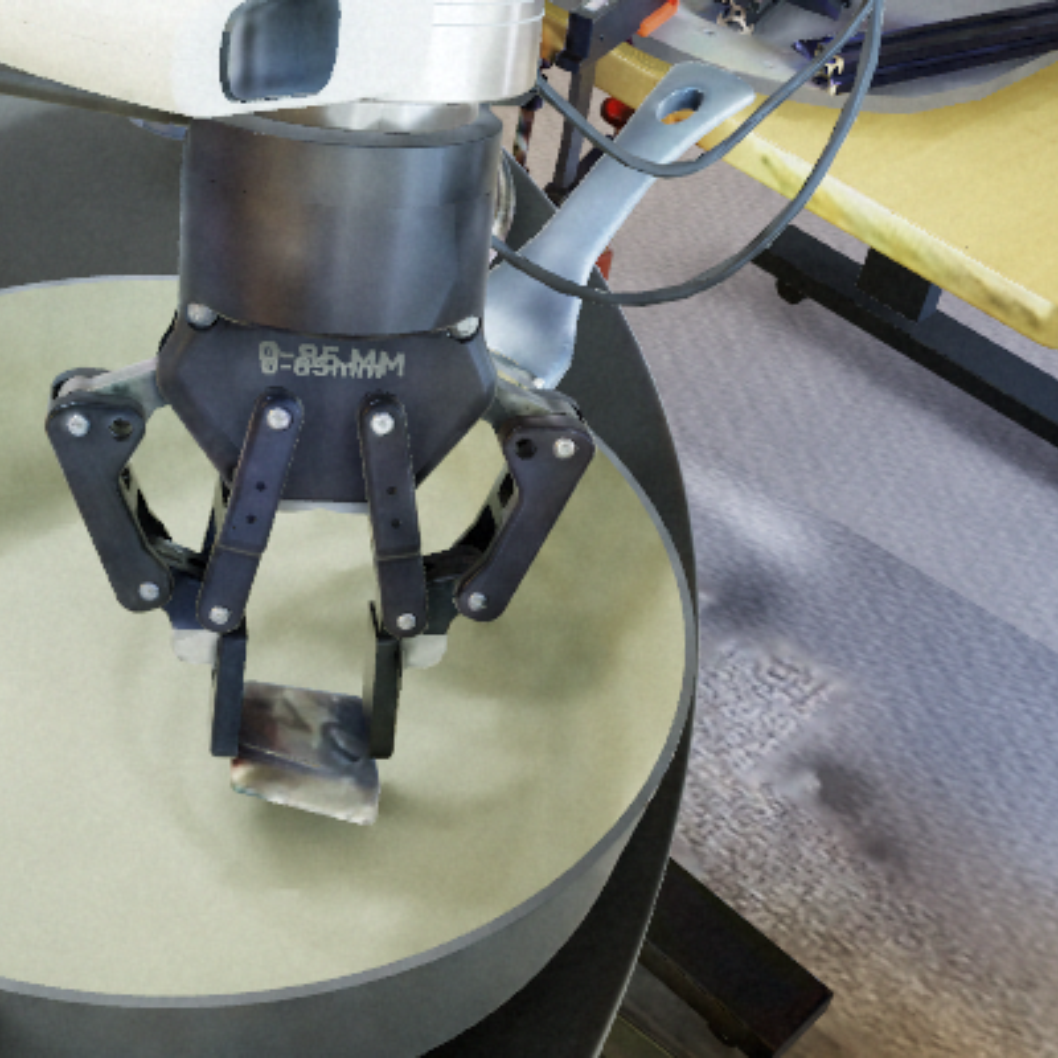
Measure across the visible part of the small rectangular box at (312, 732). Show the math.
True size: about 3.4 cm
Edges: (300, 808), (320, 690)
Size in the image = sqrt((320 - 300)^2 + (808 - 690)^2) = 120 px
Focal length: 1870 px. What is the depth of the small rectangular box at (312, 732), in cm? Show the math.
Depth = focal length * true size / size in the image = 1870 * 3.4 / 120 = 53.0 cm
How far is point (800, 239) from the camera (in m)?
2.156
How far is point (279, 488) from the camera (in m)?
0.460
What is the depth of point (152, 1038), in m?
0.402
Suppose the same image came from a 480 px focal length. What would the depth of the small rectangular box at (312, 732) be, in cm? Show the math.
Depth = focal length * true size / size in the image = 480 * 3.4 / 120 = 13.6 cm
